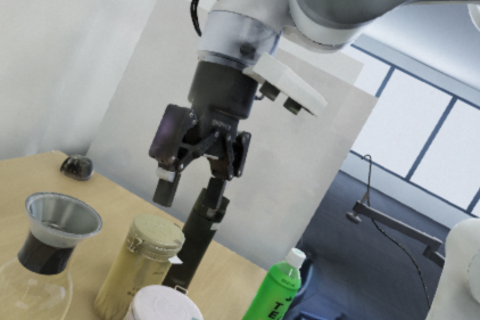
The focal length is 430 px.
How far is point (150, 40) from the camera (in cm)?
119.6
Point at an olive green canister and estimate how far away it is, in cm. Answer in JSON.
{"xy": [137, 264], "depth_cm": 67.3}
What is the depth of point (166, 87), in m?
1.197
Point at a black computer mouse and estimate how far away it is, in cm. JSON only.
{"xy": [80, 167], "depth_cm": 111.2}
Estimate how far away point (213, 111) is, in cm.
46.5
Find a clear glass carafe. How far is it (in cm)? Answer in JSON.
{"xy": [18, 317], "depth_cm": 43.1}
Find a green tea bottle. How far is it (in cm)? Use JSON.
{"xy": [269, 304], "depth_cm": 78.1}
